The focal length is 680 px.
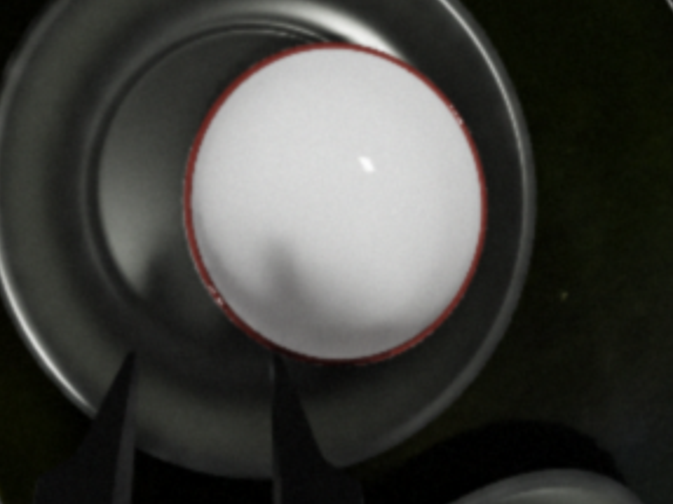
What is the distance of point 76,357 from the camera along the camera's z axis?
6.54 inches

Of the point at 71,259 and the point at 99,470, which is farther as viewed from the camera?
the point at 71,259

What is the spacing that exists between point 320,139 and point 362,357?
0.069m

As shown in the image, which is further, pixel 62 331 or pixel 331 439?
pixel 331 439

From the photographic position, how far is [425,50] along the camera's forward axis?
0.711ft

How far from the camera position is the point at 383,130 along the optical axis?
0.677 feet

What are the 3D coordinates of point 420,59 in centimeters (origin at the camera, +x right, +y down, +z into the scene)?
(2.9, -6.3, 21.9)

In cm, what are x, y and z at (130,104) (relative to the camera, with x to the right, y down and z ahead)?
(-6.3, -4.4, 19.5)

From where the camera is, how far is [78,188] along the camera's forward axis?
18.7 cm

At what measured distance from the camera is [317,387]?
21.0 centimetres

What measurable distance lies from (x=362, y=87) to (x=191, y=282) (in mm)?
78

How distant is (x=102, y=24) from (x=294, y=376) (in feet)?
0.400

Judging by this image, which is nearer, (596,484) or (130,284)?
(130,284)

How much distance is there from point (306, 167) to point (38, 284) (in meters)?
0.087

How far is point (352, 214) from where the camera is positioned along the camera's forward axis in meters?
0.212

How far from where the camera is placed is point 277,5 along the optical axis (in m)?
0.208

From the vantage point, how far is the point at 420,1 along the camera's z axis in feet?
0.670

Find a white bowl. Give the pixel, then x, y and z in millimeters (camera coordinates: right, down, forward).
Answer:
(376,162), at (13, -28, 211)
